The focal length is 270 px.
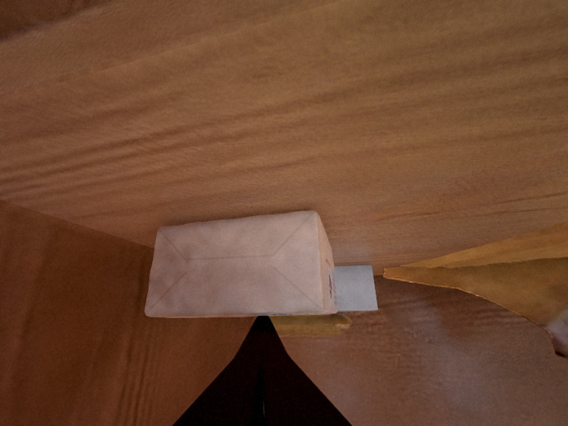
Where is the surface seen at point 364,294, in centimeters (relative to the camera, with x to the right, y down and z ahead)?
(6.3, 6.4, 20.9)

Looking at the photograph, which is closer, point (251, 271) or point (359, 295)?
point (251, 271)

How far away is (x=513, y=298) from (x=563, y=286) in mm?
29

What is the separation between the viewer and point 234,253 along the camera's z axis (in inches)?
4.00

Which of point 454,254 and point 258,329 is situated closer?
point 258,329

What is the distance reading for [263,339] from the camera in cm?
8.4

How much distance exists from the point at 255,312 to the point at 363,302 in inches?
5.47

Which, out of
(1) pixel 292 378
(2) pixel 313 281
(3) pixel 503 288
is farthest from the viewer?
(3) pixel 503 288

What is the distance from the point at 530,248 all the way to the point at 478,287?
0.171 feet

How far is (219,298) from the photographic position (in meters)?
0.097

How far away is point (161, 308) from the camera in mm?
102

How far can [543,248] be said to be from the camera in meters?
0.149

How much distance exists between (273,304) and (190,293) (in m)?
0.033

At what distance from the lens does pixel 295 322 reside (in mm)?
213

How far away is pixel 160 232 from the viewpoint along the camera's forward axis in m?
0.114

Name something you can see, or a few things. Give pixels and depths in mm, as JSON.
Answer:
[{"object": "yellow-brown envelope", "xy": [519, 273], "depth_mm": 184}, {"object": "white wrapped block", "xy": [299, 245], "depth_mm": 97}]

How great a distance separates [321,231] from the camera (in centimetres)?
10.4

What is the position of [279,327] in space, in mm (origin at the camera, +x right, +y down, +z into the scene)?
(-4, 92, 214)
